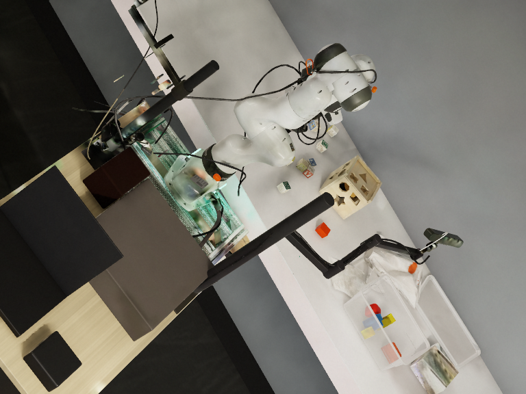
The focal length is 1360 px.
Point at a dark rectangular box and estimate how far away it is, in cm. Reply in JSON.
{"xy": [124, 165], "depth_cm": 419.0}
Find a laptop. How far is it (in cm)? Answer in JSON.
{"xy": [56, 241], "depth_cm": 384.3}
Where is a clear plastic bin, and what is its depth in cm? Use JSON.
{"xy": [355, 307], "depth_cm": 462.9}
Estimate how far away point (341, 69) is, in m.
4.094
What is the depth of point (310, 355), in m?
5.559
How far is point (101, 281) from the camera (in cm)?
397.0
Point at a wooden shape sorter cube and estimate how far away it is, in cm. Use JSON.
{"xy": [369, 188], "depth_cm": 489.7}
